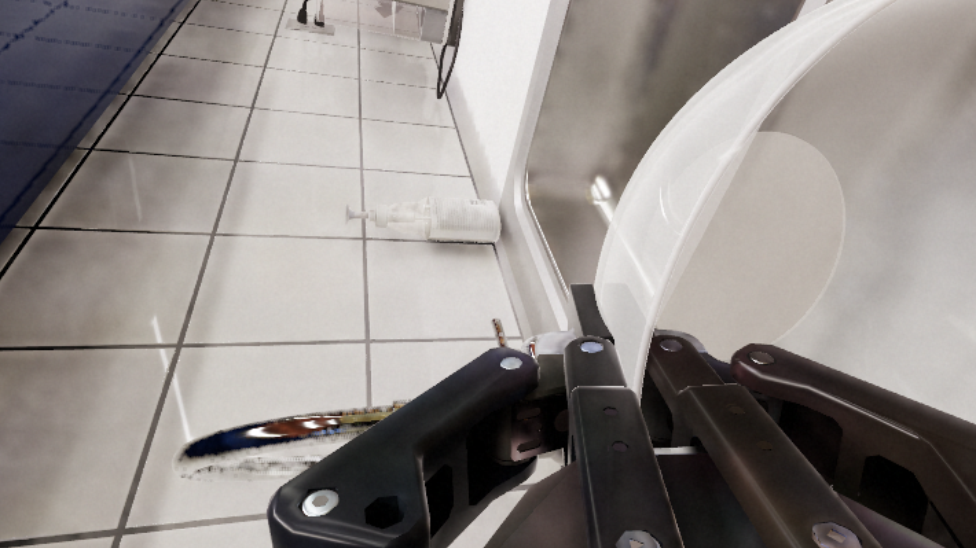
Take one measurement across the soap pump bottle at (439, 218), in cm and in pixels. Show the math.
Real size ≈ 22.5 cm
Edges: (345, 213), (500, 222)
Apparent size = √((500 − 345)² + (222 − 213)²) = 155 px
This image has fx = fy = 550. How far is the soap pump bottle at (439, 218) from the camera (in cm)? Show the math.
Depth = focal length × real size ÷ apparent size = 550 × 22.5 ÷ 155 = 79.8 cm
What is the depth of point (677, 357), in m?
0.118
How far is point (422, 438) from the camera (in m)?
0.093
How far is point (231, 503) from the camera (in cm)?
49.2
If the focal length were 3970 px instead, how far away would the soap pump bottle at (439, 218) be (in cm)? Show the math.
Depth = focal length × real size ÷ apparent size = 3970 × 22.5 ÷ 155 = 576.3 cm
